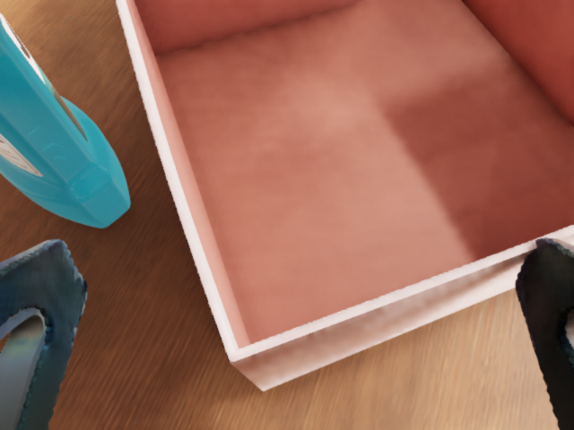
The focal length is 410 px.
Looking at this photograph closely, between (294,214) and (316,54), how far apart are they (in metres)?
0.102

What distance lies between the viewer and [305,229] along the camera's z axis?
0.181m

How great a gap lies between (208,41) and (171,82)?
0.036m

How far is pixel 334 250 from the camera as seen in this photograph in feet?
0.580

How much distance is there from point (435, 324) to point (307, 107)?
0.398 ft

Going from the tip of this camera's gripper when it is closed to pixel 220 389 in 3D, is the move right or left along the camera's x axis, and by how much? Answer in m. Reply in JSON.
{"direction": "left", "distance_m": 0.029}

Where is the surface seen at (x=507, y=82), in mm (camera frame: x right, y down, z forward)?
(118, -71, 219)

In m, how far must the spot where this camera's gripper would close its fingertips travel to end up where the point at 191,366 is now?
0.097

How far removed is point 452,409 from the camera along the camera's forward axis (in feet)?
0.498

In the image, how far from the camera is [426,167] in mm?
195

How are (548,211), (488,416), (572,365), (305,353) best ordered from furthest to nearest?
1. (548,211)
2. (488,416)
3. (305,353)
4. (572,365)

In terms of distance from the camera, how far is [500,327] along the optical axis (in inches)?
6.49

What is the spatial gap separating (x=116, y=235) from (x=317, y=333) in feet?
0.453

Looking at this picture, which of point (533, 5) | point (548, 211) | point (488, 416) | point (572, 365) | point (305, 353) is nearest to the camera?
point (572, 365)

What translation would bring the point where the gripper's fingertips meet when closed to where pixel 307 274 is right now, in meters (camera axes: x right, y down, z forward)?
(0.005, 0.015, 0.086)

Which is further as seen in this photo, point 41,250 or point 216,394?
point 216,394

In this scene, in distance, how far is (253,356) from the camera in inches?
2.87

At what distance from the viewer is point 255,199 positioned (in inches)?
7.43

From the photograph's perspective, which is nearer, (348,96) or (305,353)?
(305,353)

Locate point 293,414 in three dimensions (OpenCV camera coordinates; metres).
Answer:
(0.002, 0.074, 0.152)

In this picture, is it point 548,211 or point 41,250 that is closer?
point 41,250

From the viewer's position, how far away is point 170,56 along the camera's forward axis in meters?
0.231

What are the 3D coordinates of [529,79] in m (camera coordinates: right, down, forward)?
(0.130, -0.073, 0.220)

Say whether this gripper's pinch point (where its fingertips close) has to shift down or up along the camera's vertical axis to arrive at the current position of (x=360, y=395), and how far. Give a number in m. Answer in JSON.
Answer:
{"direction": "down", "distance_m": 0.058}

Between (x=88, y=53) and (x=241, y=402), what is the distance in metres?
0.209

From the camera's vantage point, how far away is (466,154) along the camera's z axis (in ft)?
0.652

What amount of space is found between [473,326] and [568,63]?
13.7cm
